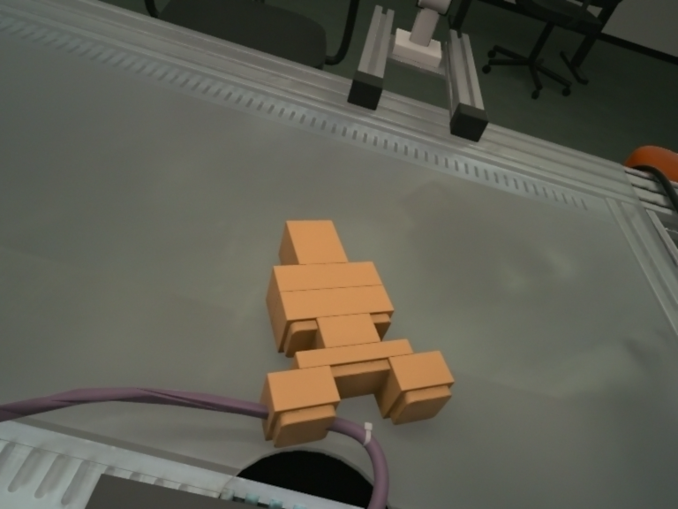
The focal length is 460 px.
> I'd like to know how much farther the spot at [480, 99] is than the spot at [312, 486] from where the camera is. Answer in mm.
279 millimetres
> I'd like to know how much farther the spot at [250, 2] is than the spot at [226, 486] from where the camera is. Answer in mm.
1317 millimetres
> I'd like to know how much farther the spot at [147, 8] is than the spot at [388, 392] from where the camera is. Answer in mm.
1120 millimetres
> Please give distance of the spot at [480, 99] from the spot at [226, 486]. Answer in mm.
487 millimetres
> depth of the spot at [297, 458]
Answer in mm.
270 millimetres
